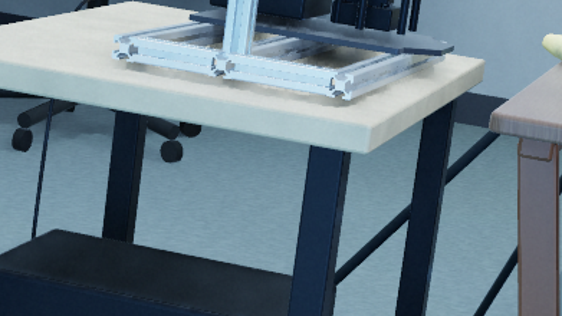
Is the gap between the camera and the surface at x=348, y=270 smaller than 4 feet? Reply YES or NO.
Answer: NO
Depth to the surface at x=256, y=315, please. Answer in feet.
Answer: 5 feet
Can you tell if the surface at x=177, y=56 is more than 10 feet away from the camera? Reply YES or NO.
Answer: NO
